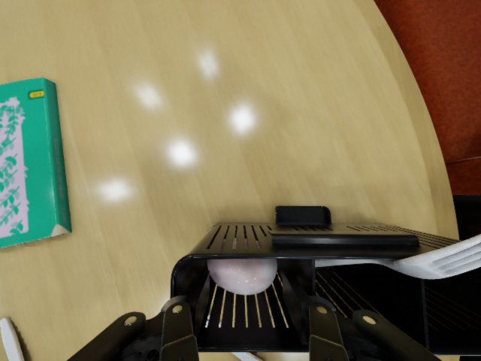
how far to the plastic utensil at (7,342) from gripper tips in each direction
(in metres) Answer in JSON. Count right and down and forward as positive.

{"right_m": -0.303, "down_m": 0.118, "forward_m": 0.080}

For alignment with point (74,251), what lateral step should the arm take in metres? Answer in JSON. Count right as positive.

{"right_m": -0.236}

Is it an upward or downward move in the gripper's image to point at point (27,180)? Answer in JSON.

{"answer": "up"}

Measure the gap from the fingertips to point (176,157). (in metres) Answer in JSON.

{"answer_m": 0.182}

